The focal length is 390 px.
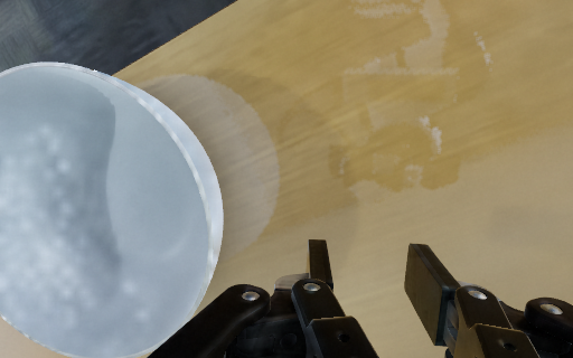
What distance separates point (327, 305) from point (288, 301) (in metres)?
0.017

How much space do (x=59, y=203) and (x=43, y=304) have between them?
0.072 m

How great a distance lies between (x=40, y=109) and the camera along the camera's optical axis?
9.79 inches

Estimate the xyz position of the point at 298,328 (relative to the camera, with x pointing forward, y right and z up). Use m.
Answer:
(0.113, 0.003, -0.044)

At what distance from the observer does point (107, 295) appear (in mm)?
278

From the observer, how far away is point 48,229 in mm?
284

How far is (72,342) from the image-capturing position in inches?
9.64

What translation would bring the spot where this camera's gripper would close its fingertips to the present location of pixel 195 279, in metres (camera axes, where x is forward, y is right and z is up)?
(0.091, -0.094, -0.029)

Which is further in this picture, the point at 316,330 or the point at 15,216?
the point at 15,216

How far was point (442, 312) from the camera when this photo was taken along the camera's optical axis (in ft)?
0.415

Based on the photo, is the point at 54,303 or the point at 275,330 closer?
the point at 275,330

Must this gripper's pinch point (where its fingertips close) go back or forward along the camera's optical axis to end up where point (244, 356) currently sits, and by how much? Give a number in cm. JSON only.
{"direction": "back", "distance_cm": 5.4}

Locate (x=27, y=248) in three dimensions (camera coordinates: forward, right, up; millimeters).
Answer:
(272, -183, -49)

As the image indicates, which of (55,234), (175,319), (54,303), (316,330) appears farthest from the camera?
(55,234)

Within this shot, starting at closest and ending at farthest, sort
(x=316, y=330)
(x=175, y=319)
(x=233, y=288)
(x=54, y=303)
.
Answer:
(x=316, y=330) → (x=233, y=288) → (x=175, y=319) → (x=54, y=303)

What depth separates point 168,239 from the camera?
0.282 meters

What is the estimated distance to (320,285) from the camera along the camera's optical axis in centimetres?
11.9

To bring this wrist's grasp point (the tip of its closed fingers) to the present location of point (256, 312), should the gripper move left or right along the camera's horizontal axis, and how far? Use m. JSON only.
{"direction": "left", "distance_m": 0.042}

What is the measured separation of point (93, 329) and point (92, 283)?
0.038 metres

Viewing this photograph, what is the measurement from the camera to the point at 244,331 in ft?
0.356

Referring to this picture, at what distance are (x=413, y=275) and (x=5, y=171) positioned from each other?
26.6 cm

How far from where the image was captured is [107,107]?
259mm

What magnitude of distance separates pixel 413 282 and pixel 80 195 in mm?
248

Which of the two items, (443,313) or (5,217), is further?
(5,217)

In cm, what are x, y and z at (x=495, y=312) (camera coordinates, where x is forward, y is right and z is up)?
(10.8, 5.8, -3.7)

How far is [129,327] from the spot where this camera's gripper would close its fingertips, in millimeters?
175

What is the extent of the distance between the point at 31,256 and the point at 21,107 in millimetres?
105
